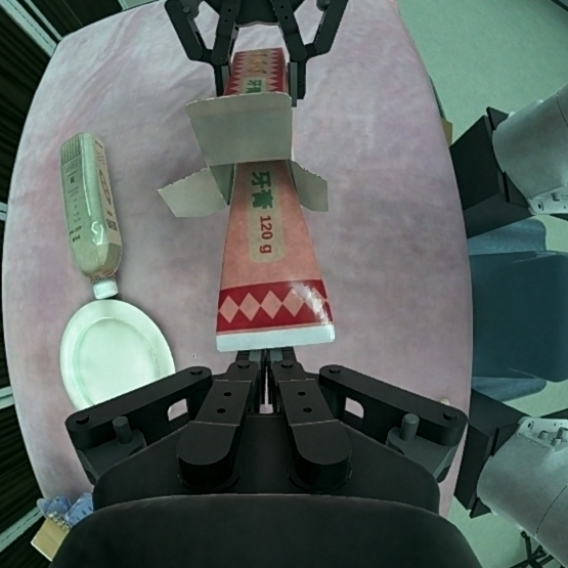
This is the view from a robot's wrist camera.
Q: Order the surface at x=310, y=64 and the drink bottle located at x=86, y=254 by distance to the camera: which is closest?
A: drink bottle located at x=86, y=254
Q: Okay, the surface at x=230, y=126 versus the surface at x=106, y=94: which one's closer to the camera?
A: surface at x=230, y=126
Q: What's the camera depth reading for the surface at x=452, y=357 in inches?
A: 12.8
